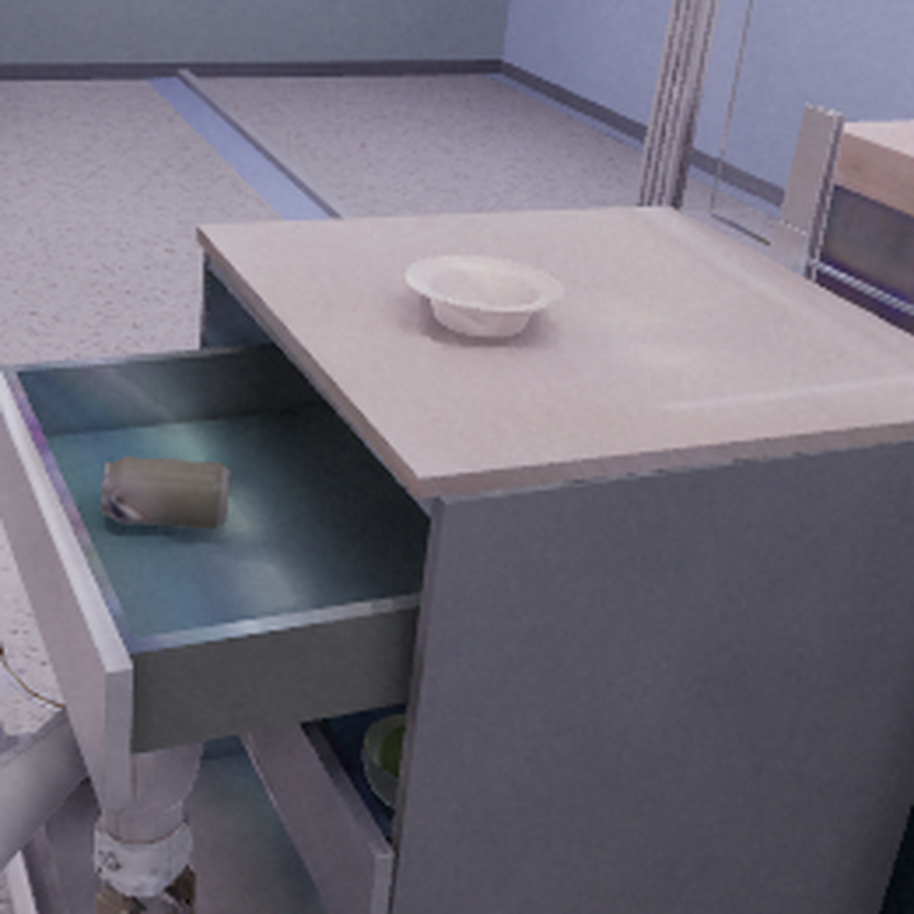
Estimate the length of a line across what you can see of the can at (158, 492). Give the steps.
Actual size ≈ 12.2 cm
Opposite edges: (101, 488), (227, 497)
Apparent size = √((227 − 101)² + (497 − 488)²) = 126 px
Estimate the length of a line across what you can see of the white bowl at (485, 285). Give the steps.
Actual size ≈ 13.5 cm
Opposite edges: (427, 295), (563, 295)
Apparent size = 563 − 427 = 136 px
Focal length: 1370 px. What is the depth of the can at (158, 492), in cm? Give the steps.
Depth = focal length × actual size ÷ apparent size = 1370 × 12.2 ÷ 126 = 132.7 cm
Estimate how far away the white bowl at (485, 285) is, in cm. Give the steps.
Depth = focal length × actual size ÷ apparent size = 1370 × 13.5 ÷ 136 = 136.0 cm
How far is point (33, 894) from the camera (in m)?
1.433
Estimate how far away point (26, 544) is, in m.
1.280
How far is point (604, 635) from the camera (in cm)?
116.4
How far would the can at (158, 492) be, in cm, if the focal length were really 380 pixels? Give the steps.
Depth = focal length × actual size ÷ apparent size = 380 × 12.2 ÷ 126 = 36.8 cm
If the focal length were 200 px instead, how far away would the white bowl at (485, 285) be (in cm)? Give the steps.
Depth = focal length × actual size ÷ apparent size = 200 × 13.5 ÷ 136 = 19.9 cm
